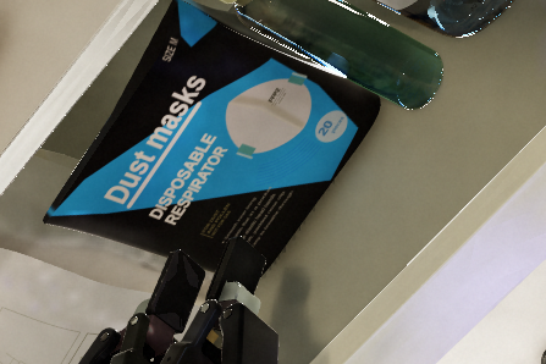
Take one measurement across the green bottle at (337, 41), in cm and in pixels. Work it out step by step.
True span ≈ 3.7 cm
Opposite edges: (324, 67), (355, 7)
Span in pixels = sqrt((355 - 324)^2 + (67 - 7)^2) = 68 px
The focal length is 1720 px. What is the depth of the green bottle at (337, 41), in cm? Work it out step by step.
Depth = focal length * true span / span in pixels = 1720 * 3.7 / 68 = 93.6 cm
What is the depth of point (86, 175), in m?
0.93
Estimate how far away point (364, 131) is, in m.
1.01
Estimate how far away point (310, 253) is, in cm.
102.0
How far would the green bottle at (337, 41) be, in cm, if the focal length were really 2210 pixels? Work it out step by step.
Depth = focal length * true span / span in pixels = 2210 * 3.7 / 68 = 120.2 cm
